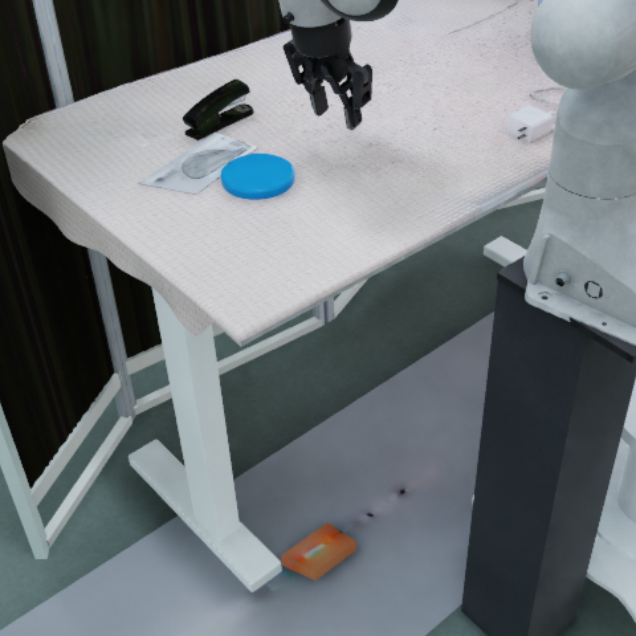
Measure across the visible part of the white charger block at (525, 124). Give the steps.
Real size ≈ 6.3 cm
Edges: (510, 132), (548, 113)
Size in the image = √((548 − 510)² + (132 − 113)²) = 42 px
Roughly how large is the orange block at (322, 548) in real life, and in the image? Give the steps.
Real size ≈ 11.2 cm
Edges: (294, 570), (344, 533)
Size in the image = √((344 − 294)² + (570 − 533)²) = 62 px
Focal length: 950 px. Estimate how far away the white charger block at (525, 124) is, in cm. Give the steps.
Depth = focal length × real size ÷ size in the image = 950 × 6.3 ÷ 42 = 142.5 cm
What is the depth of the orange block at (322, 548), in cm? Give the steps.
Depth = focal length × real size ÷ size in the image = 950 × 11.2 ÷ 62 = 171.6 cm
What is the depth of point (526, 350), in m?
1.202
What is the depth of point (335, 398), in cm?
206.1
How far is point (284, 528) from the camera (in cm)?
179.2
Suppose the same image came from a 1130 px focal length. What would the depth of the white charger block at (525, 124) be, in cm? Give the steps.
Depth = focal length × real size ÷ size in the image = 1130 × 6.3 ÷ 42 = 169.5 cm
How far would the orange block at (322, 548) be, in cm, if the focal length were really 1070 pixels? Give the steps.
Depth = focal length × real size ÷ size in the image = 1070 × 11.2 ÷ 62 = 193.3 cm
